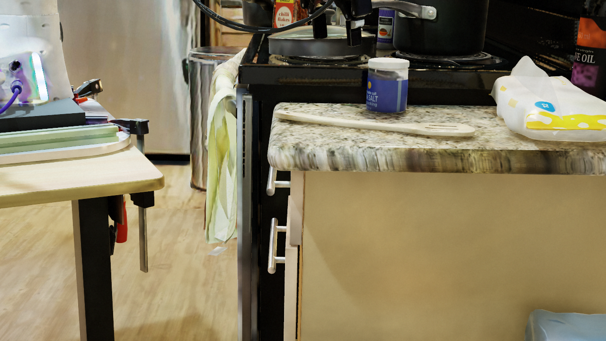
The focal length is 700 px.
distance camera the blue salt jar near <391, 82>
It's 112.0 centimetres away.
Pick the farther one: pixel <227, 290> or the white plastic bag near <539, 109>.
Looks like pixel <227, 290>.
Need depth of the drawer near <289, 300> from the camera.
The camera is 105.0 centimetres from the drawer near <289, 300>.
